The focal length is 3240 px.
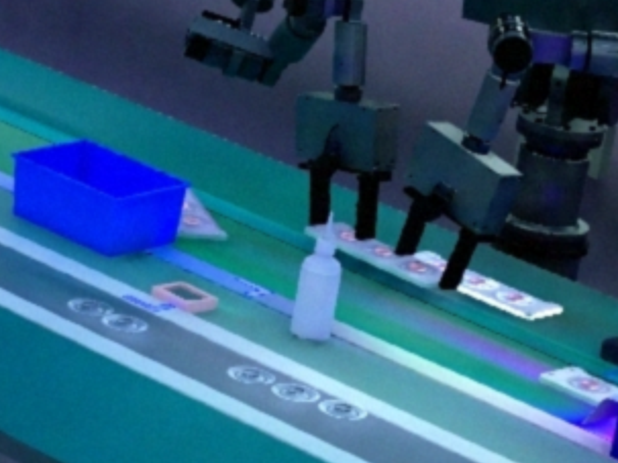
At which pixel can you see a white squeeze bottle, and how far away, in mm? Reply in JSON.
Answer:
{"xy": [323, 288], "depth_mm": 3822}

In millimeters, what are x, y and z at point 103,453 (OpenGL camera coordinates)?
(-215, -232, -3386)

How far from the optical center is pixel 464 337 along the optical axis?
12.974 ft

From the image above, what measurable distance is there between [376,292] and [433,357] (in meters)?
0.23

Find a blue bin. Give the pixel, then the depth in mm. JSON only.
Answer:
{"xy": [103, 192], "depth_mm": 4003}

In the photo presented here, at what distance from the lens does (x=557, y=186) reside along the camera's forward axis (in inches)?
179.08

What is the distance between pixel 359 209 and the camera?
13.599 ft

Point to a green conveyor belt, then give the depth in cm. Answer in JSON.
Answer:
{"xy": [472, 357], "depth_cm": 388.6}

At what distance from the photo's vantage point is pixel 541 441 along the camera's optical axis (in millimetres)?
3650

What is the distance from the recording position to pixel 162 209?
13.324 feet

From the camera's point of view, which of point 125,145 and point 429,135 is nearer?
point 429,135

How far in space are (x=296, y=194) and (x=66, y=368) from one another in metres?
0.87

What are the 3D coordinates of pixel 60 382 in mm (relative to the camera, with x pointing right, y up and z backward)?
(-274, -166, -3569)

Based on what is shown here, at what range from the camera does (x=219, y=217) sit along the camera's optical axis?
4.26 m

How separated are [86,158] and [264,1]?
0.38 m

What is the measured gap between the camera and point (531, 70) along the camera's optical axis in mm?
4517

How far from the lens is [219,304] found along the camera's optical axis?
12.856 ft

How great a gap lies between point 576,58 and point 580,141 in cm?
53.6
